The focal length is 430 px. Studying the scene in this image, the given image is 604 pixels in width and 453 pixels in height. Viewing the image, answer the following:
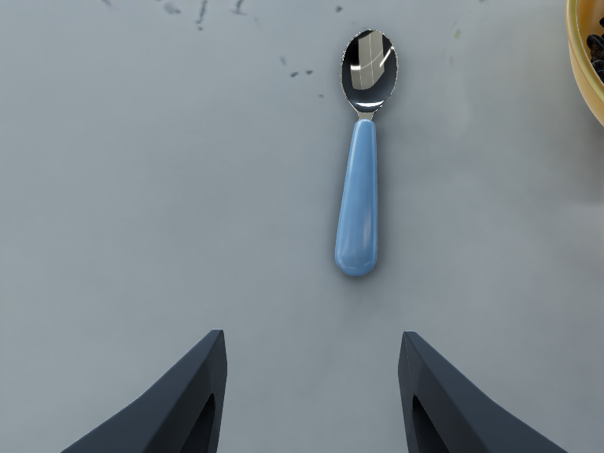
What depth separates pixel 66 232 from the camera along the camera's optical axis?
21.2 cm

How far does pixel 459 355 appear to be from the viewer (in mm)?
194

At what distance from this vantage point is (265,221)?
0.702 feet

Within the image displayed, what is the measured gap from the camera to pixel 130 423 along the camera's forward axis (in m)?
0.07

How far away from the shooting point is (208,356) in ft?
0.29

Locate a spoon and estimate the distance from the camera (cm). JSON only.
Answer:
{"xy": [362, 75], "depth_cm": 23.8}

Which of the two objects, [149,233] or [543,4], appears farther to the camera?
[543,4]

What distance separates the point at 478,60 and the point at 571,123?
0.200 feet

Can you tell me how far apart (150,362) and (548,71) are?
0.26 meters

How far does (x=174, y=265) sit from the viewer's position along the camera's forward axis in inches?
8.14

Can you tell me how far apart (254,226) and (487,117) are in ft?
0.46

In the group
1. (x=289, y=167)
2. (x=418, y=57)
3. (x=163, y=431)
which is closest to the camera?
(x=163, y=431)

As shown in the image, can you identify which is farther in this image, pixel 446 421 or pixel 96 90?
pixel 96 90

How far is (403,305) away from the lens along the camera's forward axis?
20.1cm

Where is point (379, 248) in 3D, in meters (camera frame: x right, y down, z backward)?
(0.038, 0.011, -0.210)

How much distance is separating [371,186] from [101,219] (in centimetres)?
13.5

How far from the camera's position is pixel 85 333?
197 mm

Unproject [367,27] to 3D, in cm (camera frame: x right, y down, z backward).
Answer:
(3.9, -11.7, -25.2)
